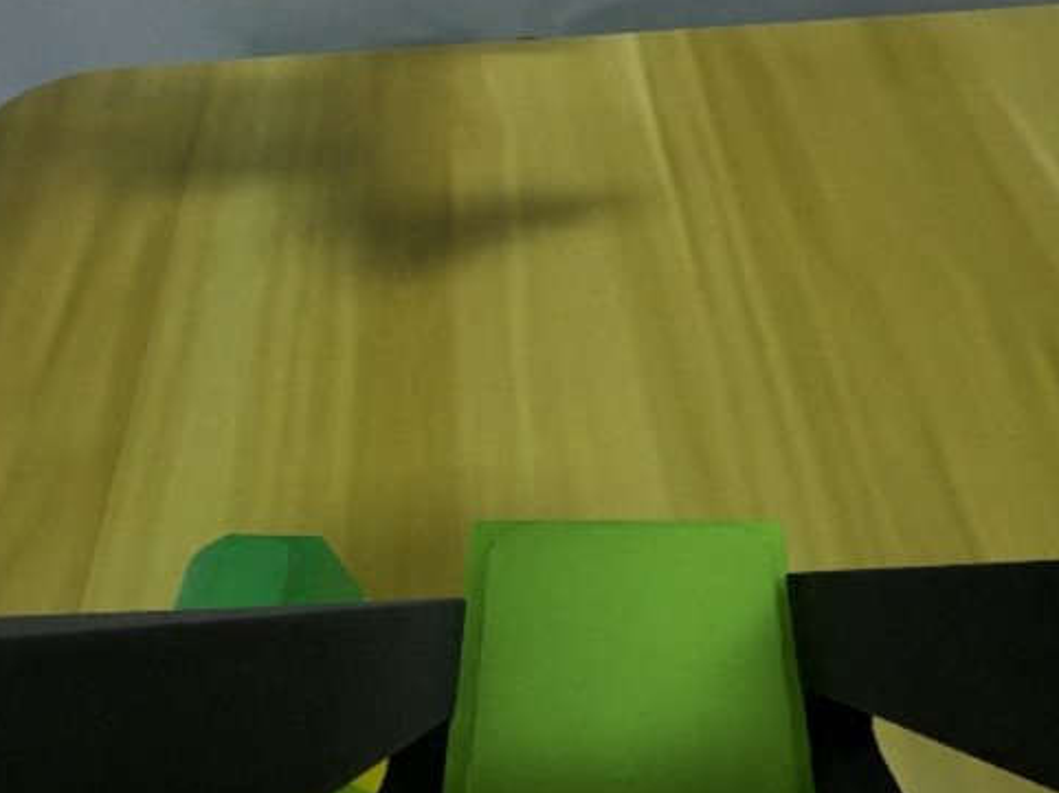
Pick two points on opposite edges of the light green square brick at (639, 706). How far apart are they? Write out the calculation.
Physical size ≈ 3.1 cm
Endpoints: (454, 706), (804, 706)
Apparent size = 804 − 454 = 350 px
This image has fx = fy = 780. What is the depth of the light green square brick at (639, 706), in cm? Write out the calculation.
Depth = focal length × physical size / apparent size = 780 × 3.1 / 350 = 6.9 cm
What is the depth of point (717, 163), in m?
0.290
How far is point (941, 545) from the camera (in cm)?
20.9
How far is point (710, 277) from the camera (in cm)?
26.0
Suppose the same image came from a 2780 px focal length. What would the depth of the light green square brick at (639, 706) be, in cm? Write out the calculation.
Depth = focal length × physical size / apparent size = 2780 × 3.1 / 350 = 24.6 cm
